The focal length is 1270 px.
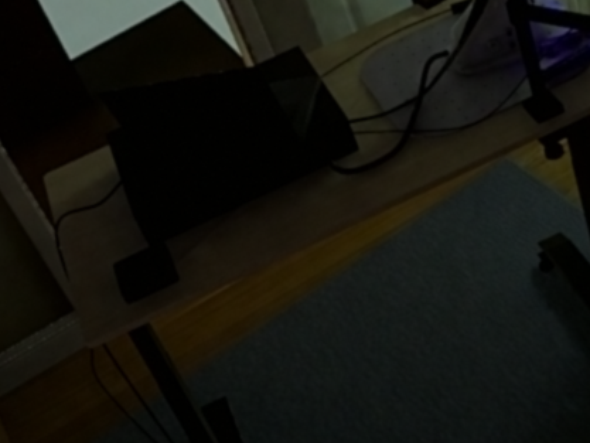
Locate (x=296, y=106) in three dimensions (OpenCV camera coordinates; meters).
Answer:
(0.003, -0.239, 2.653)

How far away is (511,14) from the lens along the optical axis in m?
2.395

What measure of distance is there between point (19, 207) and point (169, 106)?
133.3 cm

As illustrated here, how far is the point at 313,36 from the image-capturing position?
3.859 m

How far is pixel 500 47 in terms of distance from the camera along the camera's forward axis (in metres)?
2.691

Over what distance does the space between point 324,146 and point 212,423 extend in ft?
3.669

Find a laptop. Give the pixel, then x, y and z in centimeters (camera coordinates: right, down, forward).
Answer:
(258,106), at (-7.1, -22.3, 247.5)

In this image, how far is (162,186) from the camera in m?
2.623

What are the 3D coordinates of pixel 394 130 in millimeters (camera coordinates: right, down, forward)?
(205, -187, 2615)

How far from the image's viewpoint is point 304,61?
2811 millimetres

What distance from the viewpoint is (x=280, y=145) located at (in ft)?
8.443

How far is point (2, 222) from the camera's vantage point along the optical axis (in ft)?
12.201

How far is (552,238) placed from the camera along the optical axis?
11.718 ft
